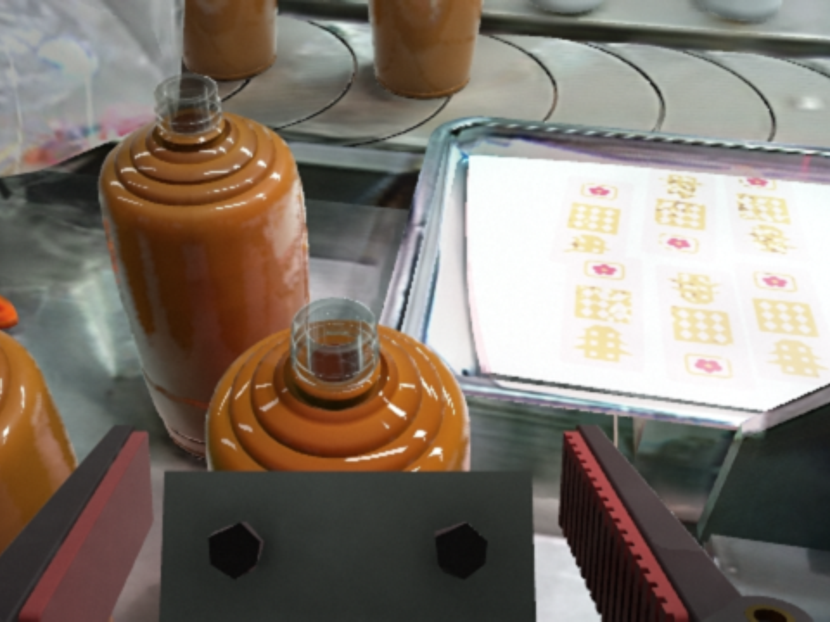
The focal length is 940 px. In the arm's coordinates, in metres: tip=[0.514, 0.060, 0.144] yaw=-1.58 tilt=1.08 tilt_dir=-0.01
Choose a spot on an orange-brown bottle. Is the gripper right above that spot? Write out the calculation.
Orange-brown bottle: pixel (166, 209)
Going straight down, the gripper lands: below the image
Offset right in the image ~ -0.074 m
Offset up in the image ~ 0.160 m
Image right, in the arm's axes = (cos(yaw), sin(yaw)) = (cos(-1.58), sin(-1.58)) = (-0.009, -1.000)
Image up, in the arm's axes = (-sin(yaw), cos(yaw)) = (1.000, -0.009)
Move = offset right * image right + offset up * image up = -0.074 * (-0.009, -1.000) + 0.160 * (1.000, -0.009) = (0.161, 0.073) m
New position = tip + move = (0.514, 0.060) + (0.161, 0.073) = (0.675, 0.133) m
Length of the move = sqrt(0.161**2 + 0.073**2) = 0.177 m
Lined up (within 0.02 m)? 0.177 >= 0.02, so no
